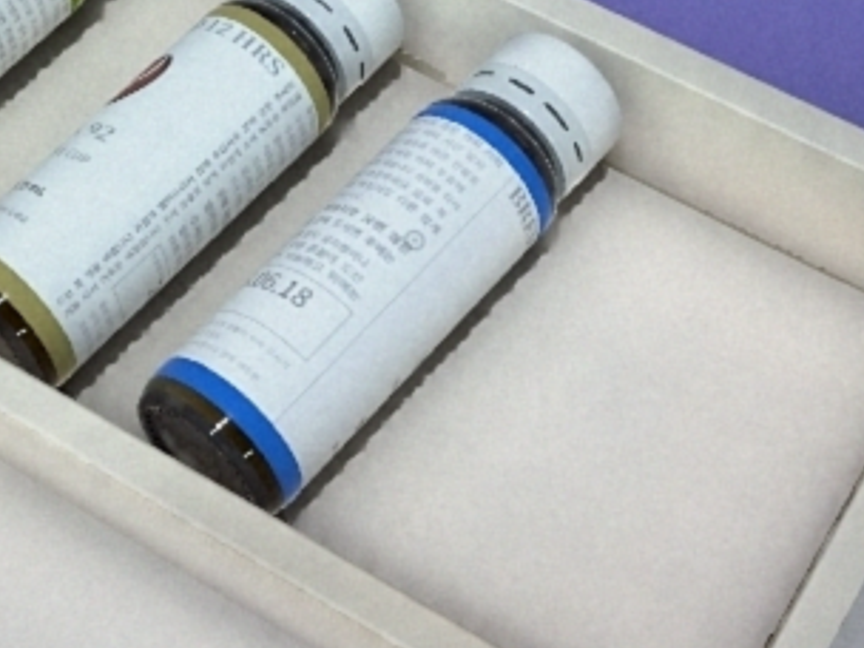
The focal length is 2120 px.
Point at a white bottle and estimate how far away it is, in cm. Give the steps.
Position in the image: (308, 370)
Opposite edges: (293, 237), (419, 363)
Span in pixels = sqrt((419 - 293)^2 + (363 - 237)^2) = 178 px
Real span ≈ 2.3 cm
Distance from the camera = focal length * real span / span in pixels = 2120 * 2.3 / 178 = 27.4 cm
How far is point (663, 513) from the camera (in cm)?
27.6
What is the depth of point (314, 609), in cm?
25.0
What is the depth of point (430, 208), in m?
0.28
